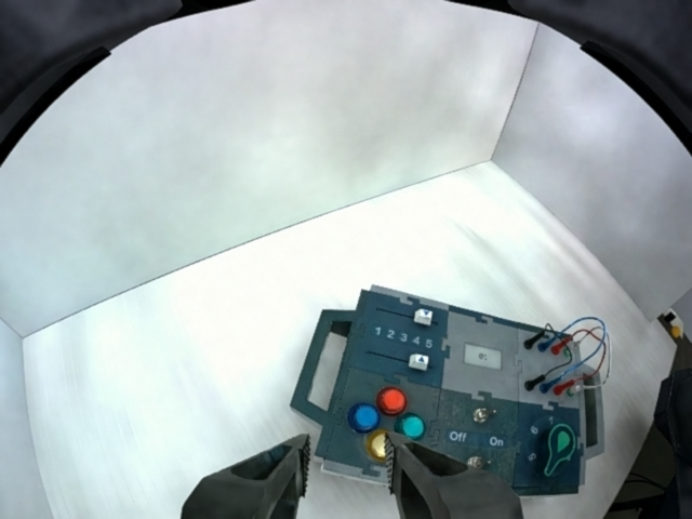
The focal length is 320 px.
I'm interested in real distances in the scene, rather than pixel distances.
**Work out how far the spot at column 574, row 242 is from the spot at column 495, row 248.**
About 25.5 centimetres, straight-line.

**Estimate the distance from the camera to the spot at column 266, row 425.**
The depth is 35.0 centimetres.

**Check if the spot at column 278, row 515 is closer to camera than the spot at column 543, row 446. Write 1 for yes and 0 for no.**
1

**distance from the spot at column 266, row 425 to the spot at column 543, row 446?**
About 32.4 centimetres.

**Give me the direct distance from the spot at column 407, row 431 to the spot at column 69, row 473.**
Roughly 44.7 centimetres in a straight line.

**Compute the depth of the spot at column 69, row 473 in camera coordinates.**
The camera is 24.7 centimetres from the spot at column 69, row 473.

